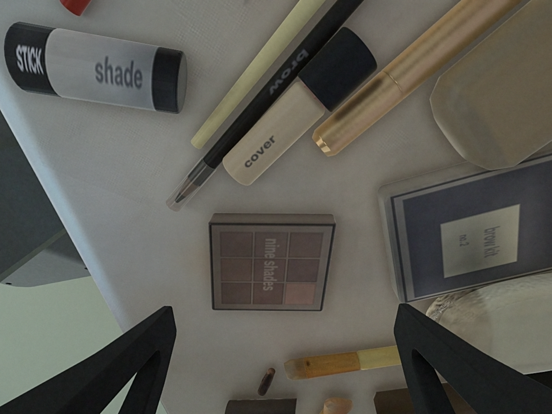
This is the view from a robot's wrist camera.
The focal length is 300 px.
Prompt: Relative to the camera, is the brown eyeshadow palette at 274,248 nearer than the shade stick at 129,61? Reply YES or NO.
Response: NO

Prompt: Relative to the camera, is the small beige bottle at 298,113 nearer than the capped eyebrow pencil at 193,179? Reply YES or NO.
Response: YES

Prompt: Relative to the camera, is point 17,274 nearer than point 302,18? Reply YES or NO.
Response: NO

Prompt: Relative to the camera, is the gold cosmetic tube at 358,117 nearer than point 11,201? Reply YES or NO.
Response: YES

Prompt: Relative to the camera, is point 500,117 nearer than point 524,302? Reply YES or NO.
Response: YES

